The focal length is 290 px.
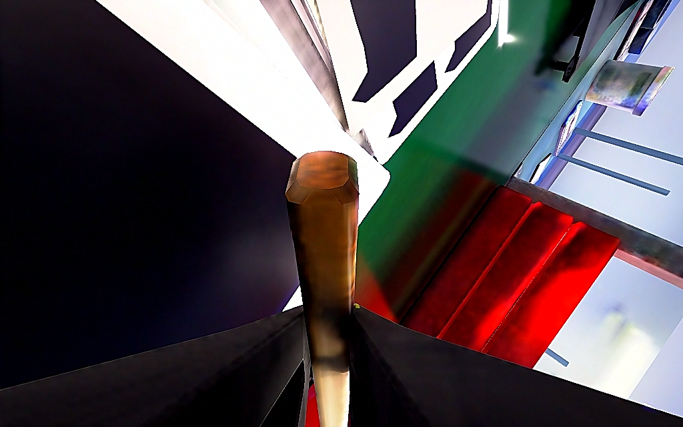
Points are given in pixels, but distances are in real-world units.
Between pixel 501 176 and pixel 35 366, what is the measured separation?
2.084ft

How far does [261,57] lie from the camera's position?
78mm

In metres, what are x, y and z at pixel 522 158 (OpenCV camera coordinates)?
(0.377, -0.115, 0.613)

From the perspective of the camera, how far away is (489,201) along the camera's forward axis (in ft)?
1.828

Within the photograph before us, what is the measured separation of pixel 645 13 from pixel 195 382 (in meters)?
1.124

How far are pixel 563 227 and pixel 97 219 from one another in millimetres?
611

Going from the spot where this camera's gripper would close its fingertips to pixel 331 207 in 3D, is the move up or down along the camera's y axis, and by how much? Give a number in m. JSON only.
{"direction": "up", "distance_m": 0.031}

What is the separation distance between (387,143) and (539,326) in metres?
0.468

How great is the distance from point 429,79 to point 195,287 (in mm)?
163

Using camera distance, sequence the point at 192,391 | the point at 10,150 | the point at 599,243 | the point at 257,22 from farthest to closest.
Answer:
the point at 599,243, the point at 257,22, the point at 10,150, the point at 192,391

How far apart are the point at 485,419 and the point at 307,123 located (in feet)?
0.314

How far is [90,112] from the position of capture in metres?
0.059

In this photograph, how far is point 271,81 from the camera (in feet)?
0.272

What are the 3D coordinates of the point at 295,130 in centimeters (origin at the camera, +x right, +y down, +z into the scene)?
(-1.5, -2.8, 9.8)

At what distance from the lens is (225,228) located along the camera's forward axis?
0.320ft

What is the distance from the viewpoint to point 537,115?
0.525 meters

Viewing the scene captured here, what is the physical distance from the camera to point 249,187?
3.78 inches

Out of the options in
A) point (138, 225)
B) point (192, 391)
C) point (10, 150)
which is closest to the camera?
point (192, 391)

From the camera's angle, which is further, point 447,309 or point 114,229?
point 447,309

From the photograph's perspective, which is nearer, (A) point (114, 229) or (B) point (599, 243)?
(A) point (114, 229)

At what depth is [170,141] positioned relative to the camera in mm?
72

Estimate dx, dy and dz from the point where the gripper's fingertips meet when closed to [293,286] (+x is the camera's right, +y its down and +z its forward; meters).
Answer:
(-0.021, 0.006, 0.067)

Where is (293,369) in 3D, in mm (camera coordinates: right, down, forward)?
(-8, 27, 51)

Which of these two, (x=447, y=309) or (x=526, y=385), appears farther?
(x=447, y=309)

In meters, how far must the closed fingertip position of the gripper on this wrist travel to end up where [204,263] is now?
0.050

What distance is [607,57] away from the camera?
712mm

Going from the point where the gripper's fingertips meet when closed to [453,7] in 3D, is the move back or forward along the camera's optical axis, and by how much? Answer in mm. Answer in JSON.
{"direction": "forward", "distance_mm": 75}
